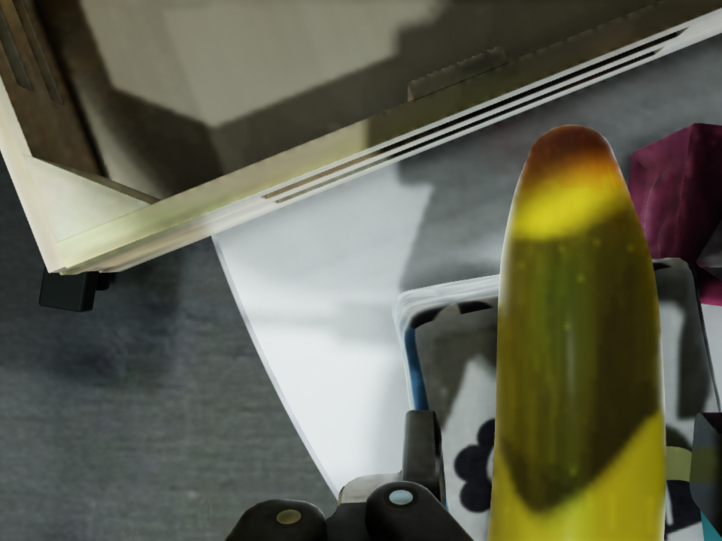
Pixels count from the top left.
Which of the surface at (335, 42) or the surface at (405, 461) is the shorter distance from the camera?
Of the surface at (335, 42) and the surface at (405, 461), the one in front from the camera's view is the surface at (405, 461).

how far away is the surface at (240, 504) from the yellow banana near (549, 448)
The distance of the yellow banana near (549, 448) from the surface at (240, 504) is about 37.2 inches.

Is the distance from the camera to the yellow banana near (549, 448) smaller than the distance from the camera to the surface at (329, 193)? Reply YES or NO.
YES

Which one is more in the foreground, the surface at (240, 504) or the surface at (645, 206)?
Comparing the surface at (240, 504) with the surface at (645, 206), the nearer to the camera is the surface at (645, 206).

How long would a straight line from the surface at (279, 267) to the surface at (329, 193) be?
The distance separating the surface at (279, 267) and the surface at (329, 193) is roughly 1.3 inches.

For my depth test, please say which of the surface at (279, 267) and the surface at (572, 488) is the farther object.
As for the surface at (279, 267) and the surface at (572, 488), the farther away is the surface at (279, 267).

What's the straight distance from the surface at (572, 488) over to the surface at (645, 206)?
The vector from the surface at (572, 488) to the surface at (645, 206) has a length of 5.2 inches.

How far from the surface at (335, 42) is the surface at (405, 461)?
The distance from the surface at (405, 461) to the surface at (335, 42) is 6.8 inches.

